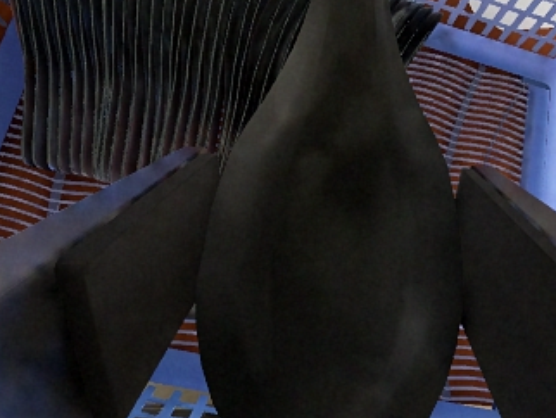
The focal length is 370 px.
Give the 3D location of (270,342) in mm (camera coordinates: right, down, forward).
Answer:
(0, 25, 71)

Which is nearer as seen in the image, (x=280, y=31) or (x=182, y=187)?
(x=182, y=187)

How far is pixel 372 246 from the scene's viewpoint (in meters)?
0.076

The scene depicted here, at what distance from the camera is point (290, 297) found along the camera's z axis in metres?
0.075

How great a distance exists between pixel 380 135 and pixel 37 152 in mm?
201

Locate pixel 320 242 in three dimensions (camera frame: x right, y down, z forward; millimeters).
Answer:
(10, 7, 79)

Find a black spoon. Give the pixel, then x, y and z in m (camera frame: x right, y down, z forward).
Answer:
(285, 342), at (0.003, 0.026, 0.072)

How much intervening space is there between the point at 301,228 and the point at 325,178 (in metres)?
0.013

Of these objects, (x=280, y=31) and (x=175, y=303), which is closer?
(x=175, y=303)

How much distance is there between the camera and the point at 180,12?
0.211m

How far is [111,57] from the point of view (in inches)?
8.59

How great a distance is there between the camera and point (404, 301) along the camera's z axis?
69mm

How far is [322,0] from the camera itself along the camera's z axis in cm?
8.4

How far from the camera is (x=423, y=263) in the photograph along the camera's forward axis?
0.224 feet

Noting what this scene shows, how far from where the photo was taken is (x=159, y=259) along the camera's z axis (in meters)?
0.053

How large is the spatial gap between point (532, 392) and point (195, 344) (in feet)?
0.666

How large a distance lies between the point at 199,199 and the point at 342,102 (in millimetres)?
42
